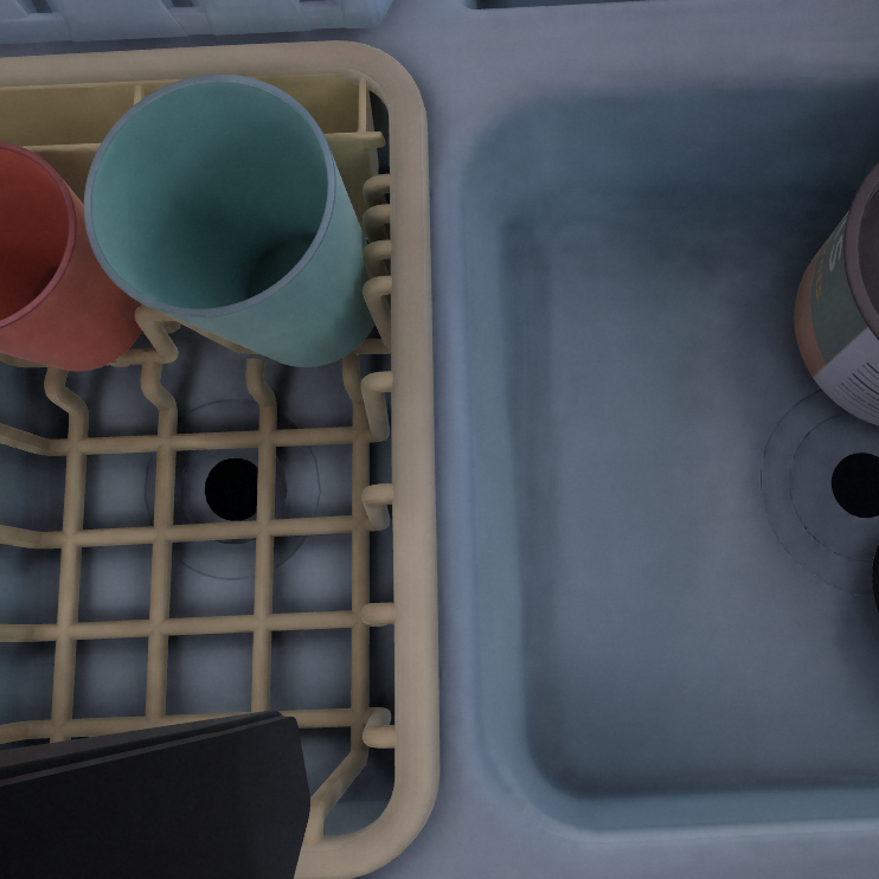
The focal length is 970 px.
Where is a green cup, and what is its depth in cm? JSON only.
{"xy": [206, 205], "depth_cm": 22.9}
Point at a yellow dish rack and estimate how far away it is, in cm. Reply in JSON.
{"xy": [33, 107], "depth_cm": 23.7}
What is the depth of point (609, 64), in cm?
23.4
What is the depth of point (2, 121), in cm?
24.2
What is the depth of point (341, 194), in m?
0.20
